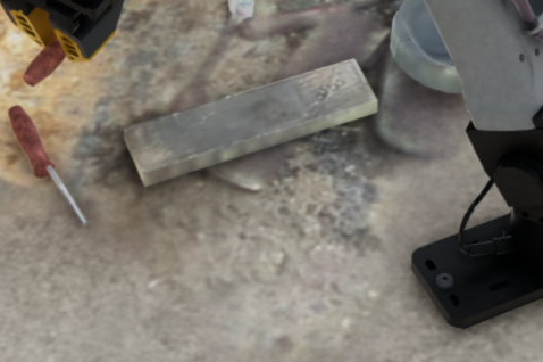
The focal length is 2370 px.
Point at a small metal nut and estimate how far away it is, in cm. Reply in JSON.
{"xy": [239, 5], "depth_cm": 188.2}
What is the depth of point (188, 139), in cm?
178.3
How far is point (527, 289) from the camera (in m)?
1.68
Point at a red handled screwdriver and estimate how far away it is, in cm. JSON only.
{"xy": [33, 79], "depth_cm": 176.4}
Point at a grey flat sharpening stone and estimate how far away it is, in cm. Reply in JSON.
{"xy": [311, 100], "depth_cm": 180.7}
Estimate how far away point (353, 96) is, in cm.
180.9
